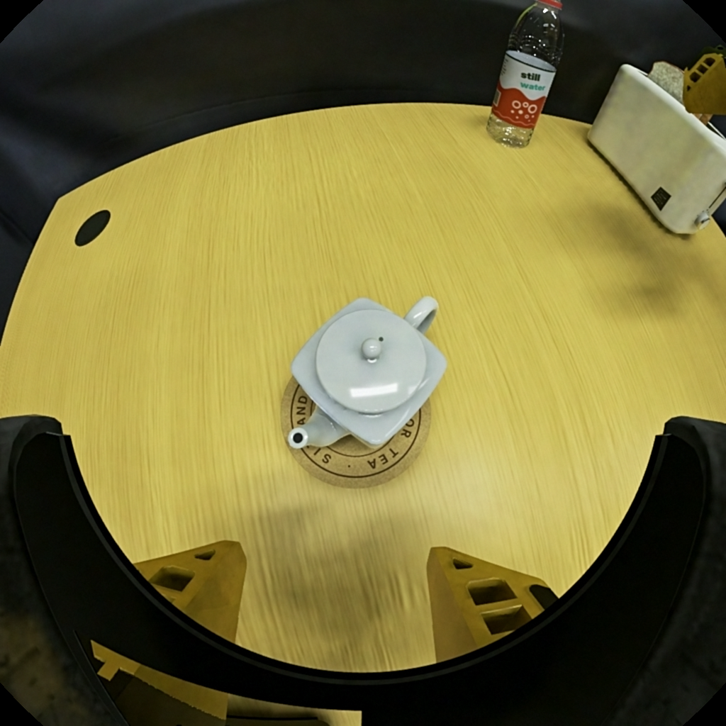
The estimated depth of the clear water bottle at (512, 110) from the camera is 289 mm.
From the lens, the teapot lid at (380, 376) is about 145 mm away.
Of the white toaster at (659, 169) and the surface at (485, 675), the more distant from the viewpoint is the white toaster at (659, 169).
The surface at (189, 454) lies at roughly 207 mm from the camera.
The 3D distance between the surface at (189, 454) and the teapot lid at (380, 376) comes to 155 mm.
